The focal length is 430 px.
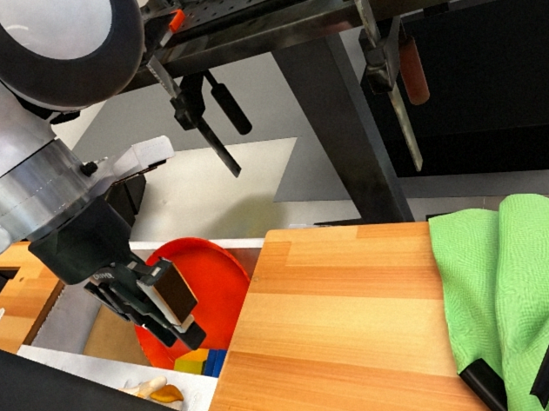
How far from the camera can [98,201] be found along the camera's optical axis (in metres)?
0.38

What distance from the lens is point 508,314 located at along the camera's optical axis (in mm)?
281

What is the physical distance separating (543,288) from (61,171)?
36.6cm

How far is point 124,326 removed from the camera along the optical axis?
2.044 ft

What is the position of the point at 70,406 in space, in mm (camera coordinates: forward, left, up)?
(259, 123, -122)

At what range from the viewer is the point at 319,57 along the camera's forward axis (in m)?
0.56

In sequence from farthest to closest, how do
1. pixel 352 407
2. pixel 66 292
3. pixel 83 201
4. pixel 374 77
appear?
pixel 66 292 > pixel 374 77 > pixel 83 201 > pixel 352 407

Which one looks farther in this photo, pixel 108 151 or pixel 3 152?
pixel 108 151

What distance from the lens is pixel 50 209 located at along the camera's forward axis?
33.7cm

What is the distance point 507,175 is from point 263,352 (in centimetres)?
88.8

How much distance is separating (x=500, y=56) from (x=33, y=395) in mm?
1183

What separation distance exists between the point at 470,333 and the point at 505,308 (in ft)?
0.11

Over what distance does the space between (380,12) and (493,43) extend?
88.0cm

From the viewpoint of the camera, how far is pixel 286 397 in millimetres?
348

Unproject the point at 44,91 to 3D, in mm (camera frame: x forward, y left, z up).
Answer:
(272, 141, 70)

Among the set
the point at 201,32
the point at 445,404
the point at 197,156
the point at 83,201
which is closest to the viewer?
the point at 445,404

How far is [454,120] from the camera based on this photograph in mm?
1017

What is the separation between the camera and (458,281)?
326 millimetres

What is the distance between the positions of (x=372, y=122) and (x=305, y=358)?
0.43 metres

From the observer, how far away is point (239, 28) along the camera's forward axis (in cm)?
49.4

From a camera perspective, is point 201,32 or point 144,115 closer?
point 201,32

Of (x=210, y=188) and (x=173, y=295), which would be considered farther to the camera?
(x=210, y=188)

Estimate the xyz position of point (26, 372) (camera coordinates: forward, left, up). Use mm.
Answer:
(240, 138, -93)
